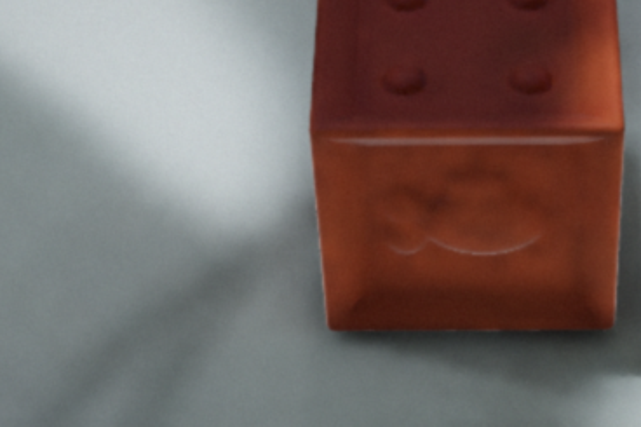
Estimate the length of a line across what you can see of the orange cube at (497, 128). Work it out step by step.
True size ≈ 5.3 cm
Opposite edges: (308, 130), (625, 127)
Apparent size = √((625 − 308)² + (130 − 127)²) = 317 px
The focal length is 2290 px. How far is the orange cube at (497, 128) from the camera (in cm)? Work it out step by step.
Depth = focal length × true size / apparent size = 2290 × 5.3 / 317 = 38.3 cm
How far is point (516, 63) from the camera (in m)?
0.403
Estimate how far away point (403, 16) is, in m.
0.413
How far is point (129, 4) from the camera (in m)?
0.493
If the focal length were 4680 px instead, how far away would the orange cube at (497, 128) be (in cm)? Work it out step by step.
Depth = focal length × true size / apparent size = 4680 × 5.3 / 317 = 78.2 cm
